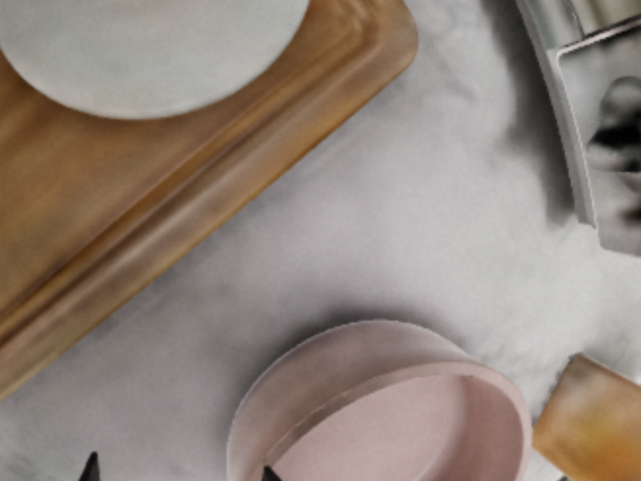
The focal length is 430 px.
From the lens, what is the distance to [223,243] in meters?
0.155

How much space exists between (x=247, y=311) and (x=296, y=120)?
0.238 ft

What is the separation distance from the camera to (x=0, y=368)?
0.119 m

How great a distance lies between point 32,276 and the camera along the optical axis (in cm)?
11.9

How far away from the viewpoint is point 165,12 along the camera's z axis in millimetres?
112

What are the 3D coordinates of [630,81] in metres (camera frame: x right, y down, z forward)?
(0.107, -0.047, 0.115)

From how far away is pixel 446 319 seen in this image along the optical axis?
0.605 feet

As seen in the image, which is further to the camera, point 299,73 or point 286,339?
point 286,339

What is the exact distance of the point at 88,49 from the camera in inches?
4.21

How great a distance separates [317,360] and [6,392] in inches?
4.40

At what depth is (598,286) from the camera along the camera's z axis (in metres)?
0.212

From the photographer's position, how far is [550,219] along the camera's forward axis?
0.641 ft

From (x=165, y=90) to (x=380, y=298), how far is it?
0.370 feet

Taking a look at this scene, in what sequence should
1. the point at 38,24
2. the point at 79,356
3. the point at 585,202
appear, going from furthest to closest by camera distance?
the point at 585,202
the point at 79,356
the point at 38,24

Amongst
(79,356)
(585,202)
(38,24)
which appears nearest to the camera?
(38,24)

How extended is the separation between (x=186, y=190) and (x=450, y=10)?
13.9 centimetres

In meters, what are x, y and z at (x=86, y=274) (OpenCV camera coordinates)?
(-0.075, 0.013, 0.127)

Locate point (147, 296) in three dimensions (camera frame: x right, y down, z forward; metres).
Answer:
(-0.063, 0.021, 0.150)

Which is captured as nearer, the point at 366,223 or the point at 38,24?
the point at 38,24

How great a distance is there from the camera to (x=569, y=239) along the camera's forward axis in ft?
0.659

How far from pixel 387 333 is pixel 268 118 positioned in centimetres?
8.3

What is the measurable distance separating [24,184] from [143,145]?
4.3 centimetres

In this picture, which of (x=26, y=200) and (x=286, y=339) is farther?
(x=286, y=339)
